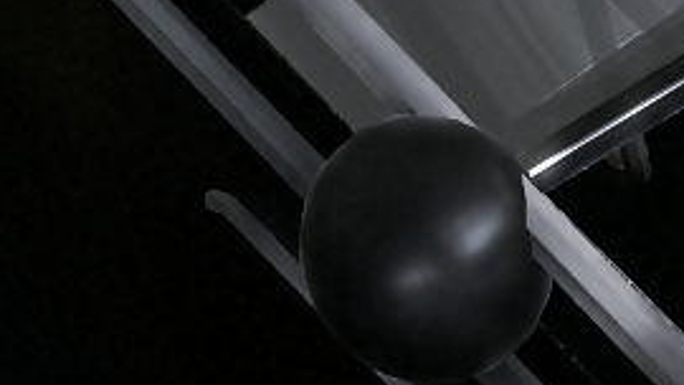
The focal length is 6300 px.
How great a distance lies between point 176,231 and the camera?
61.2cm

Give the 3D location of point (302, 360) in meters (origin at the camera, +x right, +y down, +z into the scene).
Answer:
(-0.004, 0.016, 0.602)

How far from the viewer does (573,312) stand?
0.722 meters

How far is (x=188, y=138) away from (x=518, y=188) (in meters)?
0.064

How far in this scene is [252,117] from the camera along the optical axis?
0.567 metres

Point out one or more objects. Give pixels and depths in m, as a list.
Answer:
- black round knob [399, 244]: 0.537 m

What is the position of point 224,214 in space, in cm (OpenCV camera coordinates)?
(-1.1, 0.2, 59.7)

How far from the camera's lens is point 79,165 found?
624 millimetres

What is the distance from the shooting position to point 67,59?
613 millimetres

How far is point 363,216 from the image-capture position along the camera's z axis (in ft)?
1.768

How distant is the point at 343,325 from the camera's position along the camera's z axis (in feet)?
1.782

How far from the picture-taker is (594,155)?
55.1cm
